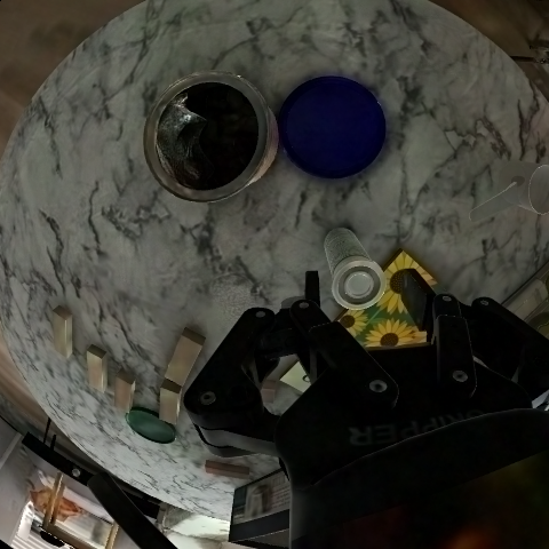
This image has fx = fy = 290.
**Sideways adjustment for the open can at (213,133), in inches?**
left: 3.9

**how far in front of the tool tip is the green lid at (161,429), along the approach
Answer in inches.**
2.8

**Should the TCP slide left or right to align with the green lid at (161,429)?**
left

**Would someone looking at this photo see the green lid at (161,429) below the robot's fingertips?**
yep

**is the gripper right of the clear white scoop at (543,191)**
nope

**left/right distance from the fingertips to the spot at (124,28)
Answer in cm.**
left: 20.0

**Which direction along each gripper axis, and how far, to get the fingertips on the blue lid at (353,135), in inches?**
right: 0.3; up: 3.5; forward: 3.2

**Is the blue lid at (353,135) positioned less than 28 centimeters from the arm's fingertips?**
yep

